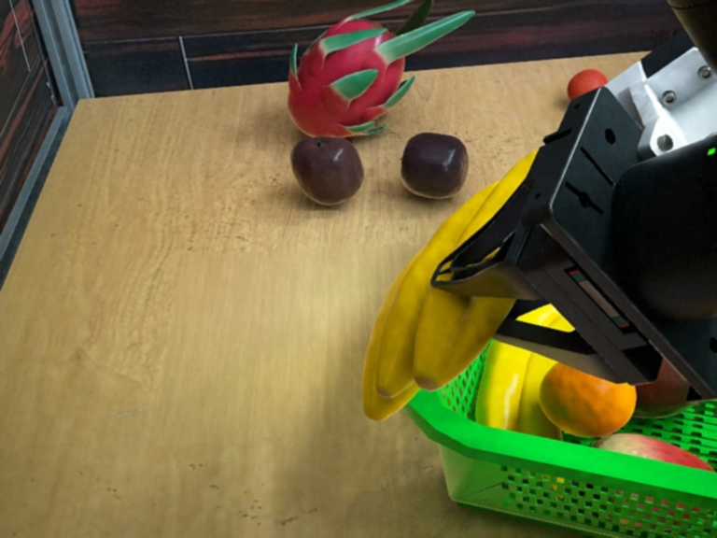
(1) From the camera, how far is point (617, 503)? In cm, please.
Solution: 54.2
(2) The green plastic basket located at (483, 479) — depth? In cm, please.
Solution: 57.1
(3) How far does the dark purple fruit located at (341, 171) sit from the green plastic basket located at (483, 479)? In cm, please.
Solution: 34.7
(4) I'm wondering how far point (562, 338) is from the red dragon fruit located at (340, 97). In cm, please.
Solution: 57.2
